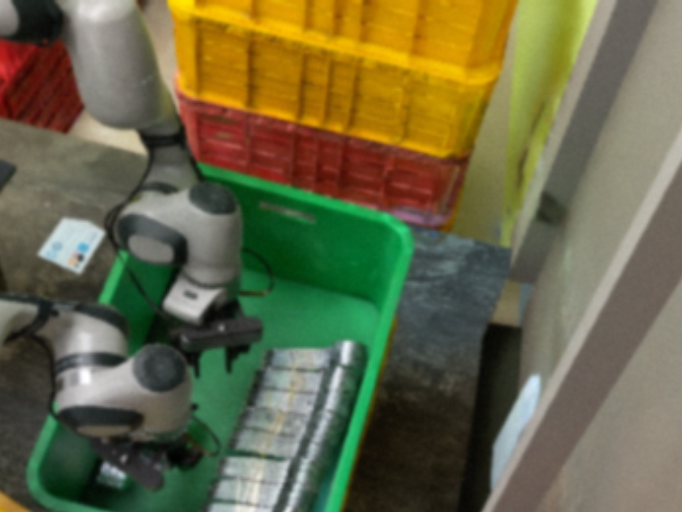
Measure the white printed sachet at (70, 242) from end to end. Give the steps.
Actual size ≈ 9.6 cm
Edge pixels: (53, 232), (91, 255)
Apparent size = √((91 - 53)² + (255 - 232)²) = 44 px
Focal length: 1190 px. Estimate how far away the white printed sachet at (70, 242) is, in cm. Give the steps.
Depth = focal length × actual size / apparent size = 1190 × 9.6 / 44 = 259.6 cm
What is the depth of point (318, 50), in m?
2.23
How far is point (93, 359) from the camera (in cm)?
156.9
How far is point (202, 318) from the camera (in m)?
1.74
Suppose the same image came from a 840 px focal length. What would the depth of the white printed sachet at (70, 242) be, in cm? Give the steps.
Depth = focal length × actual size / apparent size = 840 × 9.6 / 44 = 183.3 cm
